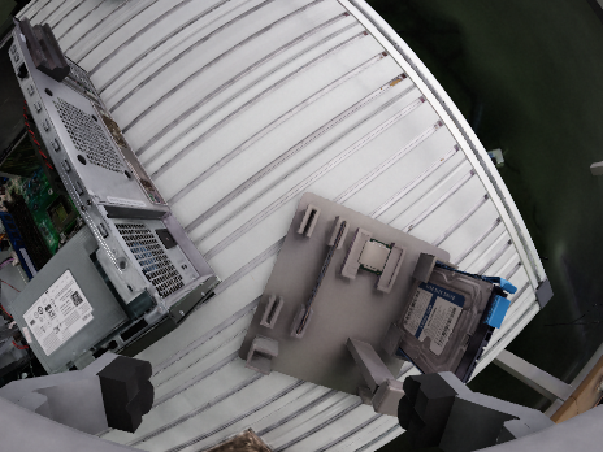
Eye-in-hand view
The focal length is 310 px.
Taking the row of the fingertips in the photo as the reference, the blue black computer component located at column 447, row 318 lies above it.
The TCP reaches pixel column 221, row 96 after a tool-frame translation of 75 millimetres to the left, 204 millimetres up and 285 millimetres forward.
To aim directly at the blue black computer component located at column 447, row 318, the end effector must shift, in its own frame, down.
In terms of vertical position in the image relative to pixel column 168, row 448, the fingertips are further up.
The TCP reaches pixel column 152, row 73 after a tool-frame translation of 173 millimetres to the left, 249 millimetres up and 284 millimetres forward.
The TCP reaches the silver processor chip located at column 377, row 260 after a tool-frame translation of 110 millimetres to the right, 4 millimetres up and 266 millimetres forward.
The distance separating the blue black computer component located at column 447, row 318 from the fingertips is 239 millimetres.
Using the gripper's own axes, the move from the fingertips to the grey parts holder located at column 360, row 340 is 98 millimetres to the right, 99 millimetres down and 278 millimetres forward.
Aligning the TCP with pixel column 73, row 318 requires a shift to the left.
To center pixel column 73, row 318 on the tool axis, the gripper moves 166 millimetres to the left and 27 millimetres down.
